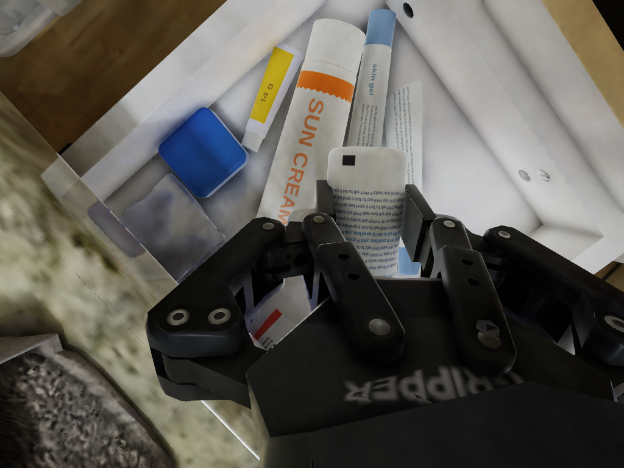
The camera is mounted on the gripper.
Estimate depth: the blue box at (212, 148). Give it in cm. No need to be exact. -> 22 centimetres
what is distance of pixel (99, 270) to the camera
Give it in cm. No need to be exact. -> 13 centimetres
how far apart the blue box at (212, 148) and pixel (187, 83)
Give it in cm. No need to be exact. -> 5 centimetres
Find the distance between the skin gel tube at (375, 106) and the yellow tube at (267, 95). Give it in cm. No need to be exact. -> 7 centimetres
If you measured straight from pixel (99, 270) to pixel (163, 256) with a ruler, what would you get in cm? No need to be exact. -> 12 centimetres
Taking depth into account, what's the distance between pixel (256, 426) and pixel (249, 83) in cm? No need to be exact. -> 21 centimetres
